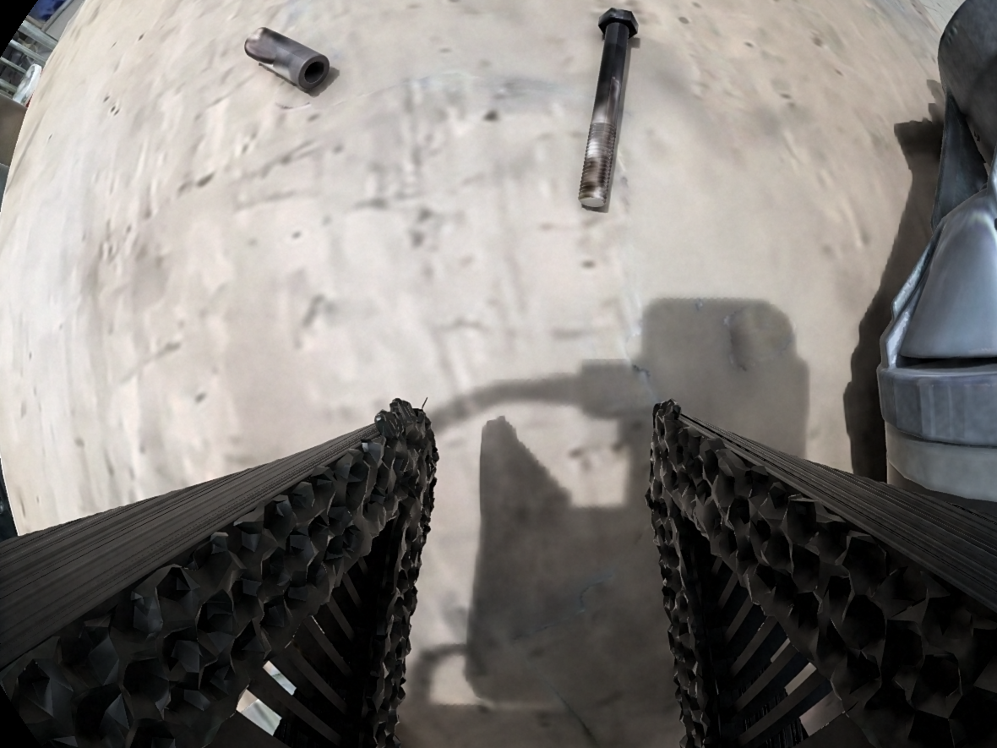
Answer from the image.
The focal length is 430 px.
The dark grey hollow cylinder at column 280, row 51: nearer than 80 millimetres to the end effector's fingertips? Write 1 for yes and 0 for no. Answer: 0
The spot at pixel column 85, row 349: nearer than 80 millimetres to the end effector's fingertips? Write 1 for yes and 0 for no. Answer: 0
The spot at pixel column 169, row 465: nearer than 70 millimetres to the end effector's fingertips? Write 1 for yes and 0 for no. Answer: 0
